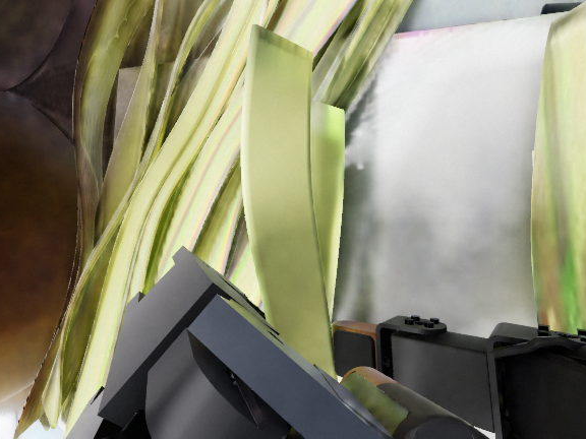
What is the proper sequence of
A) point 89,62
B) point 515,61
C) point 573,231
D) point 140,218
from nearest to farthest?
1. point 573,231
2. point 515,61
3. point 140,218
4. point 89,62

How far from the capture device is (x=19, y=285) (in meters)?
0.18

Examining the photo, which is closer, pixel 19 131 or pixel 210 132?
pixel 210 132

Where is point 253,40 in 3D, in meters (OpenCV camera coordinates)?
(-0.015, -0.067, 0.103)

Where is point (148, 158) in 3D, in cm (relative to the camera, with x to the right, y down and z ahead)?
(-9.7, -4.1, 18.2)

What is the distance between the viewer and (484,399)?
10.0 cm

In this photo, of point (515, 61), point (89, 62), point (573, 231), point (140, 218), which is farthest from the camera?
point (89, 62)

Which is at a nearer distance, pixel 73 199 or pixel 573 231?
pixel 573 231

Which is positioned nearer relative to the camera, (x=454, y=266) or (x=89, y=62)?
(x=454, y=266)

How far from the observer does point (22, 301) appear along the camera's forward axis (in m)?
0.18

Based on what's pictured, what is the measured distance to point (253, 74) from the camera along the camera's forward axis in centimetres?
10.6

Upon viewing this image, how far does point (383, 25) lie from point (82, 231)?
0.775 ft

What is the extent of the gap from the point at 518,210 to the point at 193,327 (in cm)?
16.4

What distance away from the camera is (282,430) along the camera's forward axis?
0.04 meters

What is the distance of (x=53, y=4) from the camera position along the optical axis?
0.21 metres

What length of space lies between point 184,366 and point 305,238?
0.09 meters

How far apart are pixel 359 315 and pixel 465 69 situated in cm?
14.3

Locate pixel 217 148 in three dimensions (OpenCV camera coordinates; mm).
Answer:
(-43, -40, 154)

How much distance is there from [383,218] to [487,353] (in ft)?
0.25

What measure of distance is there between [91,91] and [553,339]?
0.955 feet

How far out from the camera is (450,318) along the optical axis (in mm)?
149

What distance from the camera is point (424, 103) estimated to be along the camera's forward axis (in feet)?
0.49

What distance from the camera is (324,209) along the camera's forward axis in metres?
0.15
